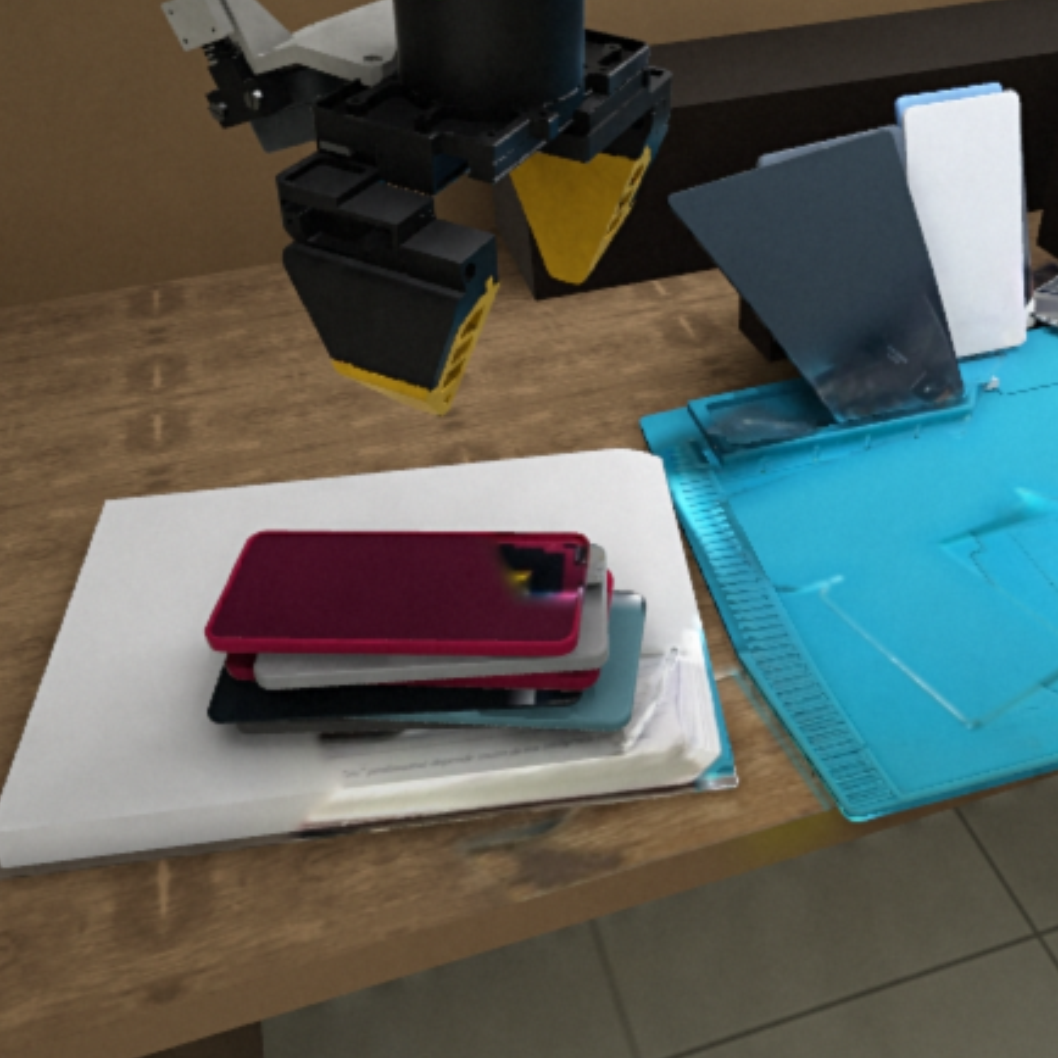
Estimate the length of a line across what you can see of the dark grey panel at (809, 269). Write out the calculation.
Physical size: about 14.7 cm
Edges: (777, 162), (855, 418)
Apparent size = sqrt((855 - 777)^2 + (418 - 162)^2) = 268 px
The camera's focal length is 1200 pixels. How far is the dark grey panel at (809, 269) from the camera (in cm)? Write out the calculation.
Depth = focal length * physical size / apparent size = 1200 * 14.7 / 268 = 65.8 cm
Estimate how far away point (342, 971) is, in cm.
44.1
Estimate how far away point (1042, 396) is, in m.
0.699
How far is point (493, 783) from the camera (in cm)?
47.8
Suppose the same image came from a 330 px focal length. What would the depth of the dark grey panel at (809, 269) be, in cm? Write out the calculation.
Depth = focal length * physical size / apparent size = 330 * 14.7 / 268 = 18.1 cm
